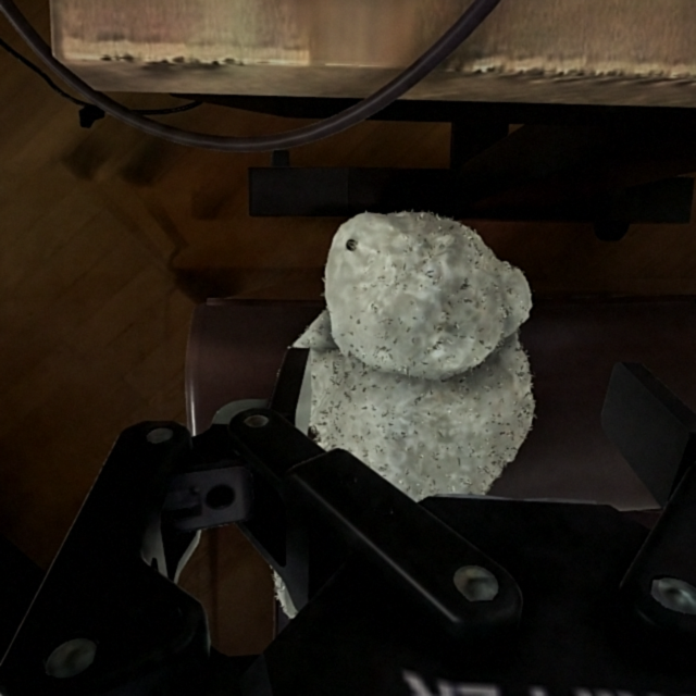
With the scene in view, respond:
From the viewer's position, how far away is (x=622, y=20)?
16.1 cm

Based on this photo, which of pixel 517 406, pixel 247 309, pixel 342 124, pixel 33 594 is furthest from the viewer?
pixel 33 594

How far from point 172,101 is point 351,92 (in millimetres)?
769

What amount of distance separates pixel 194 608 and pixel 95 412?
0.928 metres

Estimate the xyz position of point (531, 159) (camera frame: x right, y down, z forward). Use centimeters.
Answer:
(15.4, -15.8, 46.3)

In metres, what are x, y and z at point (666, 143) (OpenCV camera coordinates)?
(0.178, -0.115, 0.309)

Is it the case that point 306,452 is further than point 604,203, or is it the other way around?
point 604,203

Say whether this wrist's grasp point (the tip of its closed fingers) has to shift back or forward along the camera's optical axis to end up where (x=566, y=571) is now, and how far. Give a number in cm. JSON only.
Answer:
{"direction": "back", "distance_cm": 8.8}

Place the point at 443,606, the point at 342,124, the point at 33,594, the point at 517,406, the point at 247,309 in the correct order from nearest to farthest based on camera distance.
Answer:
the point at 443,606, the point at 342,124, the point at 517,406, the point at 247,309, the point at 33,594

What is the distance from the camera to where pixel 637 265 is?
907mm

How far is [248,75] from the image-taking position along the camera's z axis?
0.166m

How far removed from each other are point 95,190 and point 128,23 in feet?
2.601

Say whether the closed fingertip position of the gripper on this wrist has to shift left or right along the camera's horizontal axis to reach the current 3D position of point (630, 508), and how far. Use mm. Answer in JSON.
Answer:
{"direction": "right", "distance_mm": 113}

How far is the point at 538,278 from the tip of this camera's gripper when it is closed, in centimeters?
79.1

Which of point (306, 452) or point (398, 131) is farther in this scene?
point (398, 131)

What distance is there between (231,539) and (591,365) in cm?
82.6

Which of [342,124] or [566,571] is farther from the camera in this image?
[342,124]

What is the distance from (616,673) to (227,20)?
6.73 inches

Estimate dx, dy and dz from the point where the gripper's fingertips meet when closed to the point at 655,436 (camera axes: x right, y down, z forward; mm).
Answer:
(41, 16, -38)

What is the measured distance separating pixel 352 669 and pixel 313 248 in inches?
33.05

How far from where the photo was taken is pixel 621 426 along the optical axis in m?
0.149

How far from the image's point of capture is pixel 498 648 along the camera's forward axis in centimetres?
7.0

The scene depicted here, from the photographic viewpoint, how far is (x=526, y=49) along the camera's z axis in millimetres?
160

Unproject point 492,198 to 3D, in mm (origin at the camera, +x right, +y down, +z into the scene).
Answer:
(156, -161, 597)

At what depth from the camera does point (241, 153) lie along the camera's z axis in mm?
856

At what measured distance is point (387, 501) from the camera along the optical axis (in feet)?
0.284

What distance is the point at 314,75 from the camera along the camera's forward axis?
0.544 ft
